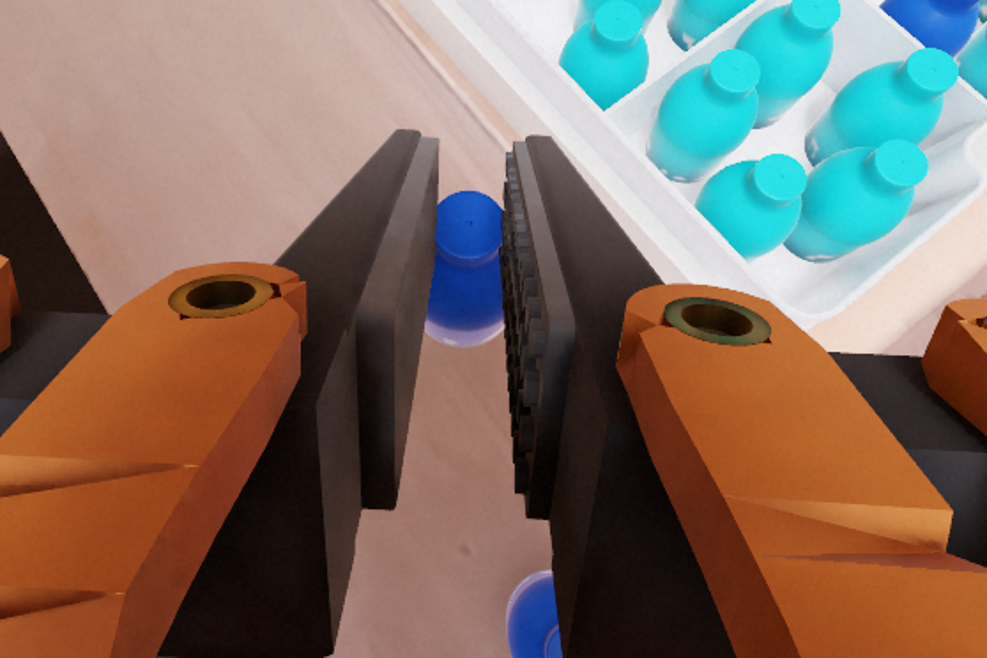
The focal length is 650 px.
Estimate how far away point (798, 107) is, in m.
0.207
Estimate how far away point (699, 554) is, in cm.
2.7
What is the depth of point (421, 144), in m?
0.099
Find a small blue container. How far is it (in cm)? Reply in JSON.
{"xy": [924, 2], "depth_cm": 17.6}
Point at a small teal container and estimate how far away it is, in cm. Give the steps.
Position in the image: (681, 153)
Edge pixels: (674, 83), (739, 145)
Span in the image = √((739 − 674)² + (145 − 83)²) = 90 px
Physical span ≈ 2.4 cm
Depth = focal length × physical span ÷ span in the image = 650 × 2.4 ÷ 90 = 17.3 cm
